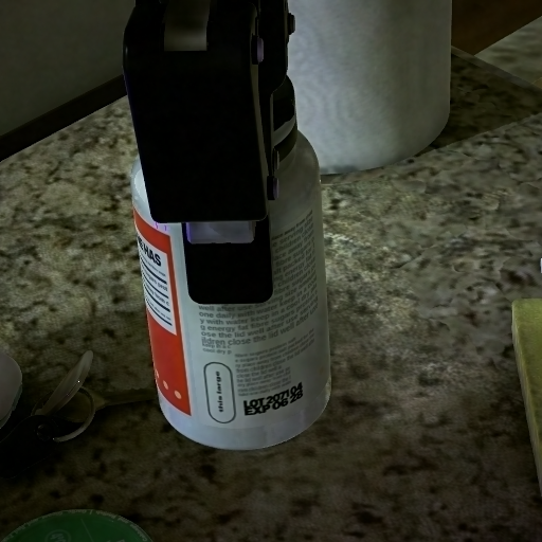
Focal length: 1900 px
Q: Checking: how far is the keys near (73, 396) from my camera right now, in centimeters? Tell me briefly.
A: Close to 83.1 cm.
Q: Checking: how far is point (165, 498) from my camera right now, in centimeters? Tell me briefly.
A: Close to 78.8 cm.
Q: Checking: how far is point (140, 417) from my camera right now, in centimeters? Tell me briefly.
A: Close to 82.8 cm.
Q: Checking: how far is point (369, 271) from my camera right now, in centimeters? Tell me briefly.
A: Close to 90.0 cm.
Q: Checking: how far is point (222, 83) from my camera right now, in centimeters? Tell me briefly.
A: Close to 40.4 cm.
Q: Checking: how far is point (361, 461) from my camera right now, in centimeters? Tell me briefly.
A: Close to 79.9 cm.
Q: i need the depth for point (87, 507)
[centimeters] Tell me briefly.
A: 78.7 cm from the camera.
